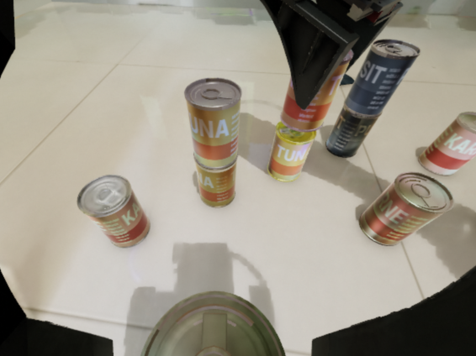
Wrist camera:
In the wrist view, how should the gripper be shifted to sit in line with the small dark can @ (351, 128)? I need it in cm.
About 20.1 centimetres to the right and 14.9 centimetres up.
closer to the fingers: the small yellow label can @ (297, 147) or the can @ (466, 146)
The small yellow label can is the nearer one.
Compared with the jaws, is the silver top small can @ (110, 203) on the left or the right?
Confirmed: left.
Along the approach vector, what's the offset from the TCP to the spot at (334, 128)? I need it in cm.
27.1 centimetres along the approach axis.
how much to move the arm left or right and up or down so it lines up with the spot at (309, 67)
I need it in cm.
About 8.6 centimetres to the right and 17.4 centimetres up.
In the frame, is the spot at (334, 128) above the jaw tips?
Yes.
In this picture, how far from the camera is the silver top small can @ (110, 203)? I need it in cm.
The depth is 22.3 centimetres.
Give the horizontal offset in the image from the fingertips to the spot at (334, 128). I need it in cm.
Probably 18.9 centimetres to the right.
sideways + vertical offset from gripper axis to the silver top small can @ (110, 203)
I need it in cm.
In the tool frame, pointing the fingers straight at the silver top small can @ (110, 203) calls for a shift of 11.1 centimetres to the left and 4.5 centimetres up.
